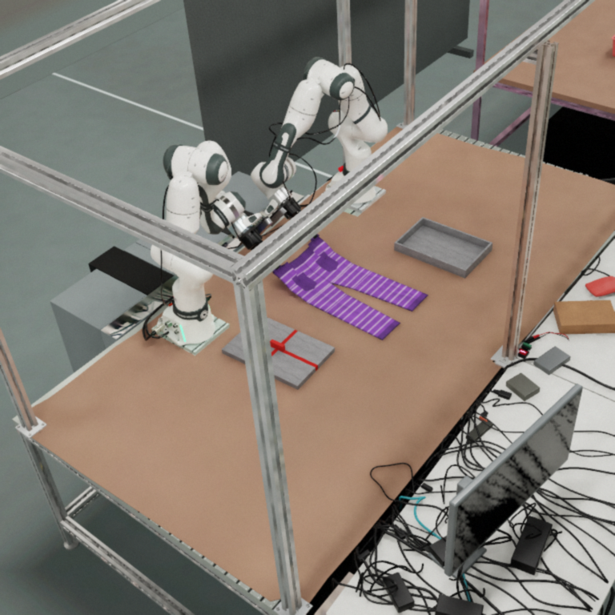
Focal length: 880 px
<question>I'm wondering how far the carton seen at 575,316 is from the box seen at 418,242. A rough figure will do. Reply in plain English.</question>
<answer>I'd say 0.7 metres.</answer>
<question>Next: overall length of the box seen at 418,242. A rough figure will do. Reply in plain English.</question>
<answer>It measures roughly 0.3 metres.</answer>
<question>distance from camera to the trousers? A rough figure will do. Reply in plain English.</question>
<answer>3.4 metres from the camera.</answer>
<question>What distance separates the box seen at 418,242 from the camera? A rough figure will do. Reply in plain English.</question>
<answer>Close to 3.6 metres.</answer>
<question>Along the viewing direction, how far away is the red rounded block? A rough figure will do. Reply in plain English.</question>
<answer>About 3.3 metres.</answer>
<question>At what distance from the camera does the carton appear? A rough figure will do. Reply in plain English.</question>
<answer>I'd say 3.1 metres.</answer>
